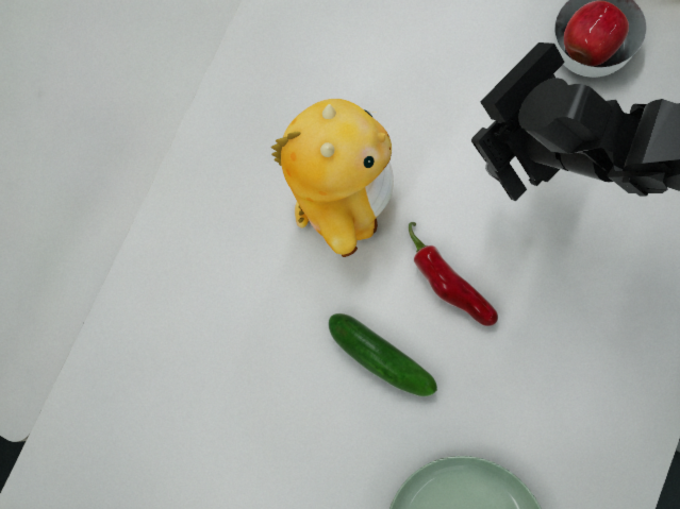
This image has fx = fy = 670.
From the viewpoint, the red apple at <593, 32> is farther than pixel <632, 135> by approximately 0.229m.
From the viewpoint, pixel <49, 13> is farther than the orange toy dinosaur at <337, 183> by approximately 0.361m.
The distance from the camera to the green cucumber at <369, 342> comes out to 0.857m.
Going straight from the orange toy dinosaur at <337, 183> to pixel <549, 441> covers 0.424m.
Relative to the camera, the red chili pepper at <431, 261> sits at a depth of 0.867m.
